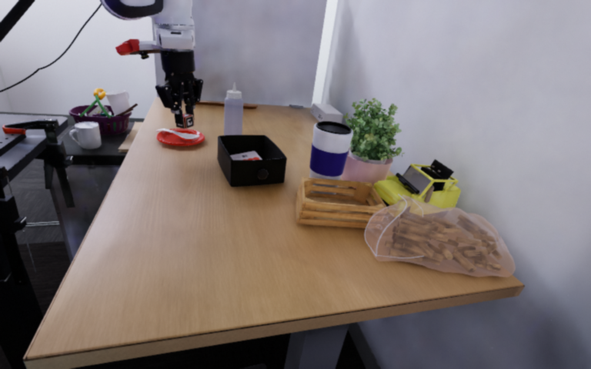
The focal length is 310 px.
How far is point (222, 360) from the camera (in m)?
1.053
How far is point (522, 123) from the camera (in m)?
0.585
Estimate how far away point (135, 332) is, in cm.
36.7
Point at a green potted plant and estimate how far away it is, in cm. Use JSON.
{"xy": [367, 149], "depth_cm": 71.9}
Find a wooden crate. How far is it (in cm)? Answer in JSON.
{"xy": [315, 203], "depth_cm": 59.3}
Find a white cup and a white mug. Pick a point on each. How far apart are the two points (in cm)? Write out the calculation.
White cup: pixel (324, 149), depth ≈ 66.0 cm
White mug: pixel (83, 131), depth ≈ 103.7 cm
Offset across the image ≈ 78.9 cm
Depth offset = 103.7 − 66.0 = 37.7 cm
Straight-line distance = √(offset across the image² + depth offset²) = √(78.9² + 37.7²) = 87.4 cm
